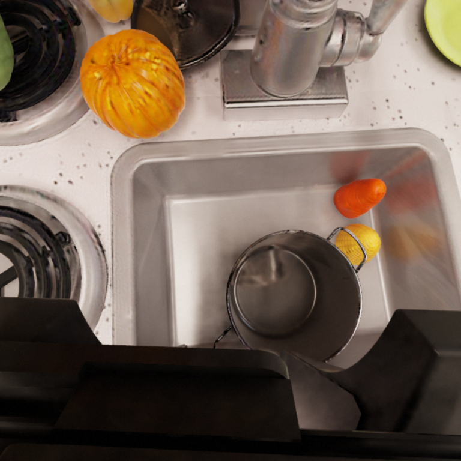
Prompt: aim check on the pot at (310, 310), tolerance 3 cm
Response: No

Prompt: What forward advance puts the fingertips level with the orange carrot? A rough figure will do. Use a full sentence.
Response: Only counting the approach direction, the orange carrot is forward of the fingertip plane by 12 cm.

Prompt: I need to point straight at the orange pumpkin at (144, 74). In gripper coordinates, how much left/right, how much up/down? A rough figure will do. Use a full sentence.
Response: It's 5 cm to the left and 14 cm up in the gripper's frame.

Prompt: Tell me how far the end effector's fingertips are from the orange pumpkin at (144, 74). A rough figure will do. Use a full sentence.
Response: Distance from the claw tips to the orange pumpkin at (144, 74) is estimated at 16 cm.

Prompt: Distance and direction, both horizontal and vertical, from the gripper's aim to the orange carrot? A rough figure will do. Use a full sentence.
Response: The sideways and vertical offset from the gripper's axis to the orange carrot is 10 cm to the right and 5 cm up.

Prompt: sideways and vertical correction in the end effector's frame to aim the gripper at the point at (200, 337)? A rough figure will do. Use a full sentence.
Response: The gripper should go 3 cm to the left and 6 cm down.

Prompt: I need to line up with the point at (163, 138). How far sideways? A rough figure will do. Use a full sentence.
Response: Centering the tool tip on the point at (163, 138) calls for a sideways translation of 5 cm to the left.

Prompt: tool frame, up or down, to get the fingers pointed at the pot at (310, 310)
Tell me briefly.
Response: You'd move down.

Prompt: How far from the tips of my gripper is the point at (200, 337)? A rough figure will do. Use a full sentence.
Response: Right now, the point at (200, 337) is 9 cm from the gripper tips.

